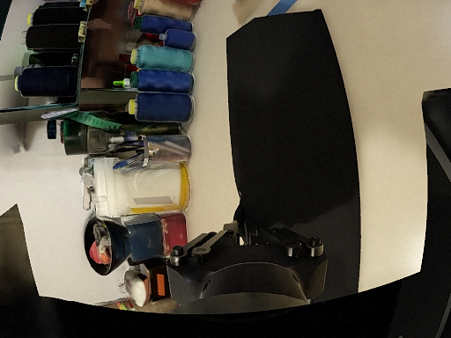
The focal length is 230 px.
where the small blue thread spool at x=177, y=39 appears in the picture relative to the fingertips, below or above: above
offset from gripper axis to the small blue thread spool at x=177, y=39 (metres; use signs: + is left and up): [0.104, 0.275]
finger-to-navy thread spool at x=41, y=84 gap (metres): 0.375
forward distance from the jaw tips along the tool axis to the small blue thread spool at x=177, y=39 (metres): 0.140
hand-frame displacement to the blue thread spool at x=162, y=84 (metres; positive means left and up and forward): [0.127, 0.188, 0.141]
